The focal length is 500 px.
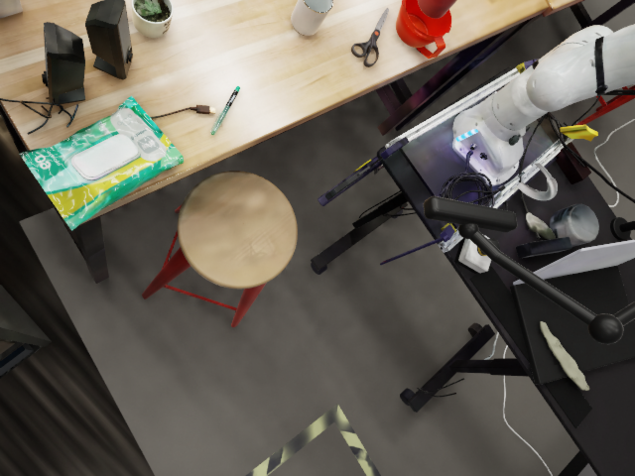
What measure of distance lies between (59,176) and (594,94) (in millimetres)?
1044

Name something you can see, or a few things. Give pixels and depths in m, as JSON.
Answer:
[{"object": "wooden stool", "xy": [220, 223], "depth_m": 1.345}, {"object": "speaker", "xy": [105, 34], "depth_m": 0.875}]

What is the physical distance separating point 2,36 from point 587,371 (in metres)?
1.559

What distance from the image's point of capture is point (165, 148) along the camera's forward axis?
987mm

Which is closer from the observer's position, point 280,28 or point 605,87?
point 605,87

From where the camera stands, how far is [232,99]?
3.532ft

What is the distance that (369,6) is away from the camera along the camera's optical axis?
4.222ft

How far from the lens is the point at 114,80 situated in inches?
39.53

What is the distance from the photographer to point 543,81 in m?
1.000

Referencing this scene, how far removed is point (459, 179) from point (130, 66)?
0.817m

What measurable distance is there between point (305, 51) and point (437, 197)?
60.2 cm

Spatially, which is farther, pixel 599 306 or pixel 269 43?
pixel 599 306

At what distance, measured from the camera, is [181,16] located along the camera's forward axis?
1.089 meters

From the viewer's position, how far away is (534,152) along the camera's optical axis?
143.4cm

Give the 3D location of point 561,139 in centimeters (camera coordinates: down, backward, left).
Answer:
(-28.2, -142.4, -69.5)

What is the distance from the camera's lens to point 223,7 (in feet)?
3.713

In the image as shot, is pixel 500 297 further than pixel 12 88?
Yes

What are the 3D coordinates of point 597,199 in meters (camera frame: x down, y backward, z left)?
(-0.114, -1.493, -0.839)
